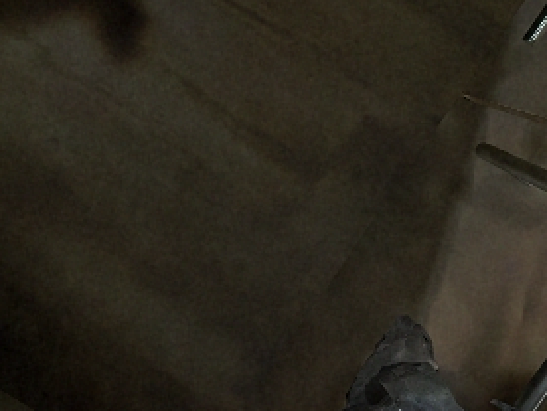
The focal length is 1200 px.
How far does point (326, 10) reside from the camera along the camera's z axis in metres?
1.273

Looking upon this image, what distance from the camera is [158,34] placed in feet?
4.165

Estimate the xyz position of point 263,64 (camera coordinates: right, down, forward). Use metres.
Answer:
(-0.010, -0.151, 1.279)

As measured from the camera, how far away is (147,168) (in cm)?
129.0

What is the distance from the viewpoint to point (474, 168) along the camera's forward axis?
976 mm

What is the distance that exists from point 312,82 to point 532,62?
324 millimetres

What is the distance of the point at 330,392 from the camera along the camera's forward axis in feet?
3.177

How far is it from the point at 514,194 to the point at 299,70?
480 millimetres

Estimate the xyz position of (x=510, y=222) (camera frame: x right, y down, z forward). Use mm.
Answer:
(163, 12, 817)

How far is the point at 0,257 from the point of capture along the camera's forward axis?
1297mm

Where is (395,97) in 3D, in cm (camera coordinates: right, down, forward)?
(13.3, -11.7, 129.0)

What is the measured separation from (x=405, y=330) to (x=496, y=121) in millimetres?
400

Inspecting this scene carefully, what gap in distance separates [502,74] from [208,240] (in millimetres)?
390

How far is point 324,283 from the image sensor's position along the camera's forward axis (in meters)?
1.317

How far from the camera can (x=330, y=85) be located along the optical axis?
1.285 meters

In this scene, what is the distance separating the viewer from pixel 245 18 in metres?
1.271

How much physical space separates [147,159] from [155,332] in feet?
0.625

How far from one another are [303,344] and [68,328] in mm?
298
